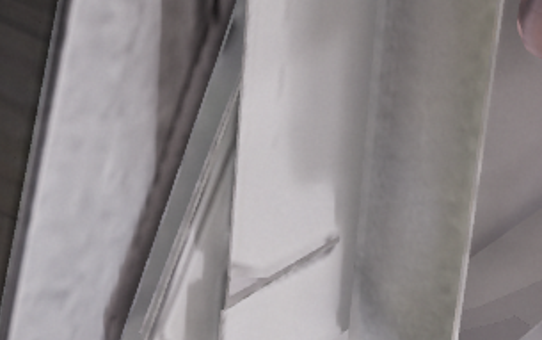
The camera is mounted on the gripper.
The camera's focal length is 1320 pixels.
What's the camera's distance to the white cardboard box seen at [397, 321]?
Around 18.0 cm.
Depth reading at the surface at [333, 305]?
Around 18.1 cm.
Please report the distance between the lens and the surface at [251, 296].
Around 16.4 cm.
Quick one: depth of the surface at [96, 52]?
Around 14.3 cm.
